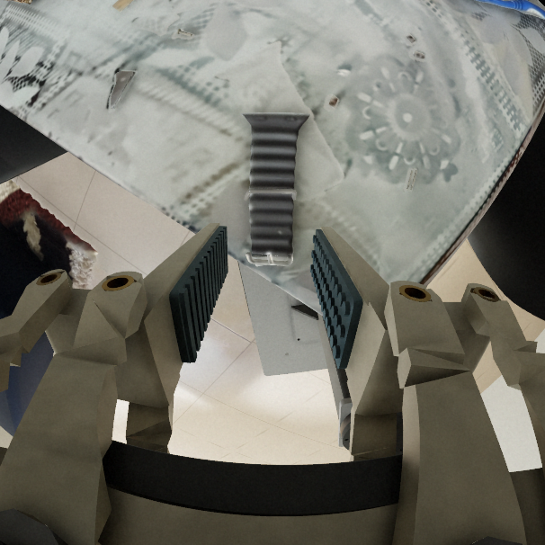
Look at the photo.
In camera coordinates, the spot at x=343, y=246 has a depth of 7.8 centimeters.
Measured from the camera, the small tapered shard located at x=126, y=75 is 10.6 centimeters away.
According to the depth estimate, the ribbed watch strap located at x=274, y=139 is 12.4 centimeters from the camera.
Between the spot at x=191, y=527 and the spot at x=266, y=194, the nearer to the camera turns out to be the spot at x=191, y=527.
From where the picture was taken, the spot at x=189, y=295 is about 5.6 centimeters away.
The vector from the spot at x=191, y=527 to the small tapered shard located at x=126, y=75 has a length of 17.8 centimeters.
